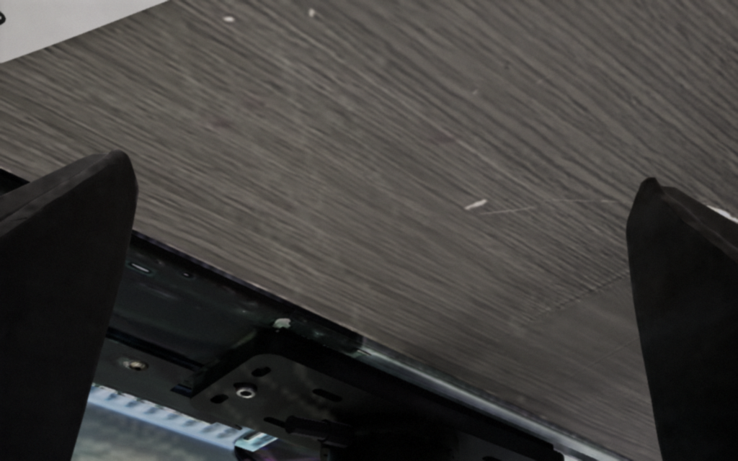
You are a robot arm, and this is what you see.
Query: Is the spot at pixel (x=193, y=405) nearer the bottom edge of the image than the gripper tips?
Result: Yes.
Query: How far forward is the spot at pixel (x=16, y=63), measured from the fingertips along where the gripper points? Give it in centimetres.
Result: 8.9 centimetres.
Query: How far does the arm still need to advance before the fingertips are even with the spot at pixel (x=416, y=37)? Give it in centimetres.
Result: 9.3 centimetres.
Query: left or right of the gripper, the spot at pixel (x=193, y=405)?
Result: Left.
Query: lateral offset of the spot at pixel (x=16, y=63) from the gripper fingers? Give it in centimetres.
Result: 11.2 centimetres to the left.
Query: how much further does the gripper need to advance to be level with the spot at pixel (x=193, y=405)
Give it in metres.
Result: 0.054 metres.
